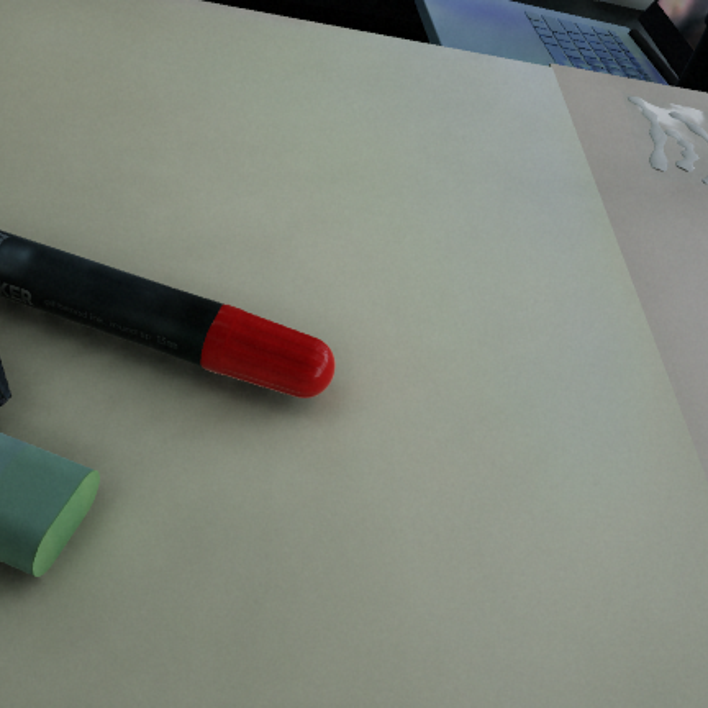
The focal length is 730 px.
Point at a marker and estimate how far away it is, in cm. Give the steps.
Pixel: (163, 330)
Opposite edges: (51, 314), (71, 254)
Apparent span = sqrt((71 - 51)^2 + (314 - 254)^2) = 63 px
Real span ≈ 1.8 cm
Distance = focal length * real span / apparent span = 730 * 1.8 / 63 = 20.9 cm
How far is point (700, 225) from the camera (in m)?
0.316
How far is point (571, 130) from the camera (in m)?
0.356
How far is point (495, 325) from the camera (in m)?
0.247
